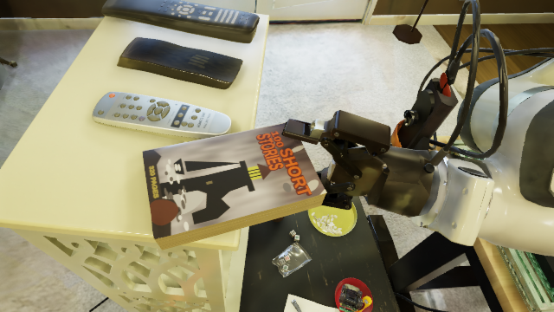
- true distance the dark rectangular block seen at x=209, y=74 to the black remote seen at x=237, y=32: 10 cm
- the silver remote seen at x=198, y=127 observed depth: 37 cm
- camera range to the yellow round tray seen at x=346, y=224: 116 cm
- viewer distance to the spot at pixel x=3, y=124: 170 cm
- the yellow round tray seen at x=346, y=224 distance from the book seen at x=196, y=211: 93 cm
